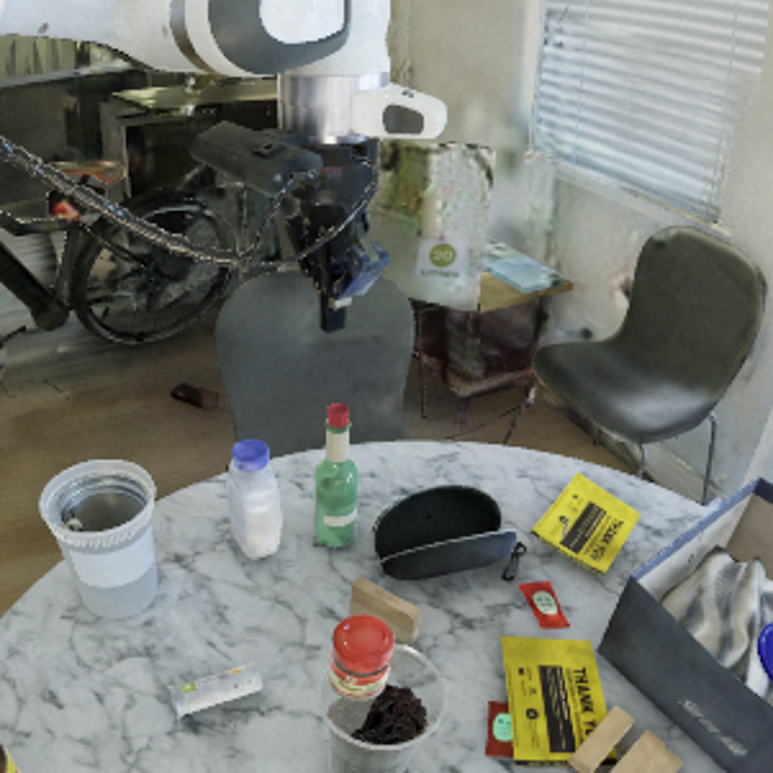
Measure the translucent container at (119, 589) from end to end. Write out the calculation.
Physical span ≈ 16.5 cm
Edges: (95, 460), (100, 616)
Span in the image = √((100 − 95)² + (616 − 460)²) = 156 px
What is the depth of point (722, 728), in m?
0.507
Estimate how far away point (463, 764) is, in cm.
55.9
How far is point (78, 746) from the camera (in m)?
0.574
